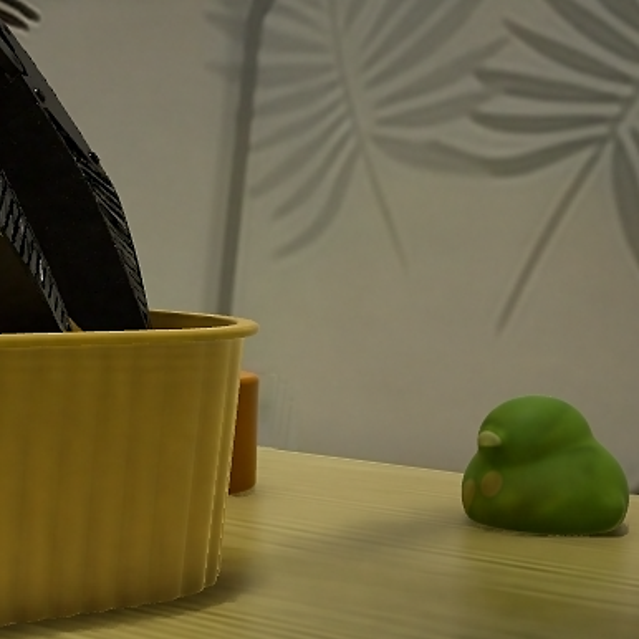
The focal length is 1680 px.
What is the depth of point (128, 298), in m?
0.43
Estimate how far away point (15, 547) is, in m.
0.35
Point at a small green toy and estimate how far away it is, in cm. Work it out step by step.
Position in the image: (558, 470)
Edge pixels: (468, 465), (618, 465)
Size in the image = 618 - 468 = 150 px
Physical size ≈ 4.2 cm
Depth = focal length * physical size / size in the image = 1680 * 4.2 / 150 = 47.0 cm
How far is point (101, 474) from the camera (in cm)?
36.0
